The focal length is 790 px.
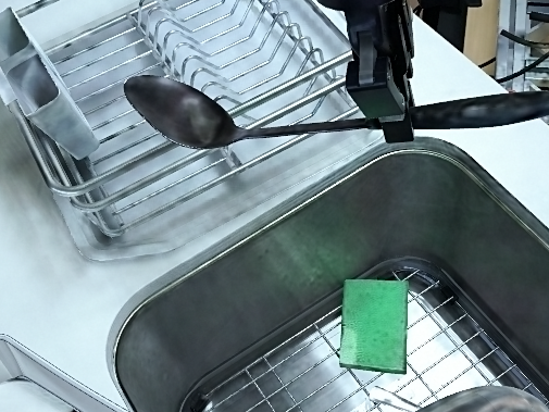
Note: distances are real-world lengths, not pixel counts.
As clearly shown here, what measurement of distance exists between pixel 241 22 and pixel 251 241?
268 millimetres

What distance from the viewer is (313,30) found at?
92.9cm

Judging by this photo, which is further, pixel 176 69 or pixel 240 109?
pixel 176 69

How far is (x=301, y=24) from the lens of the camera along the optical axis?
93.8 centimetres

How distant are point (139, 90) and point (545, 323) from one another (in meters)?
0.49

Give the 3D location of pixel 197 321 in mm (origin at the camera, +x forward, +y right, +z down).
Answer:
(849, -83, 124)

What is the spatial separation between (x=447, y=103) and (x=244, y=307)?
39.5 centimetres

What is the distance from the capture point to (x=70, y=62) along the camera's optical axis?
3.112 ft

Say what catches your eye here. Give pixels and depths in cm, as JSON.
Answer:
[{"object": "green sponge", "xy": [362, 339], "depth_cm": 92.3}, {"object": "utensil holder", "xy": [33, 84], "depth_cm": 79.4}, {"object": "metal dish rack", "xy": [329, 63], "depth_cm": 72.2}, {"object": "metal spoon", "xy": [197, 110], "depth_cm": 65.1}]

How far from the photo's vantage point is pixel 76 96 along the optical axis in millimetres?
915

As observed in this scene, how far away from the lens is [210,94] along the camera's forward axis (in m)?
0.89

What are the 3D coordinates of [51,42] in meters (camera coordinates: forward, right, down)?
(0.967, -0.274, -0.201)

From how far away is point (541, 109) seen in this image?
550 mm

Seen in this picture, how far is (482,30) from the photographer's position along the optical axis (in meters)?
1.18

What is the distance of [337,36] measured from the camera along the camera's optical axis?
0.89 m

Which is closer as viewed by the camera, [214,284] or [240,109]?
[240,109]

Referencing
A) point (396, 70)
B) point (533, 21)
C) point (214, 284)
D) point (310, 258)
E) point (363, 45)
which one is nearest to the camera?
point (363, 45)

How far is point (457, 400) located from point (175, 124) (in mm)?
385
